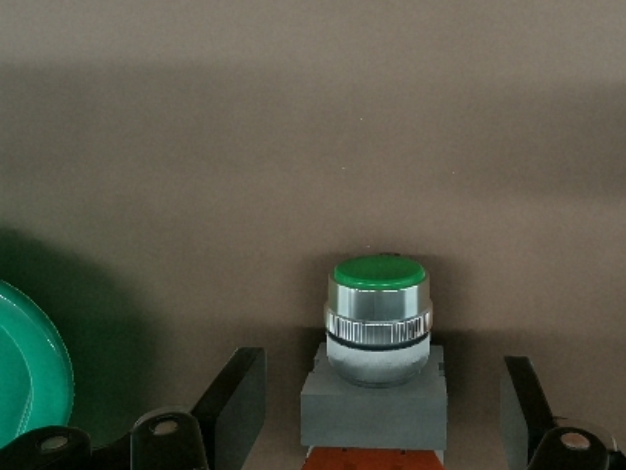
How far is pixel (571,334) laterally from where the fingertips are in cm? Answer in JSON. Count left as positive.
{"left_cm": -5.3}

How far forward, along the gripper's axis, is pixel (571,334) from the tips of the jaws in cm? Answer in JSON.
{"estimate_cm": 1.3}

My hand camera: how far up or down to pixel (571,334) from my aim in cm? Answer in JSON. Count down as positive.
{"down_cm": -0.9}

Which direction along the image's vertical axis must the gripper shift to point at pixel (602,307)? Answer in JSON.
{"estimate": "up"}

How far laterally do the gripper fingers have to travel to be aligned with pixel (450,186) in cm? Answer in JSON. Count left as positive.
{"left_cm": -1.7}

Along the approach axis only, how far from the fingertips to pixel (450,186) in cm? Answer in JSON.
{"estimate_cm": 1.3}

In which lateral direction, left or right, does pixel (602,307) sit relative to the gripper? Answer in JSON.
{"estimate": "right"}

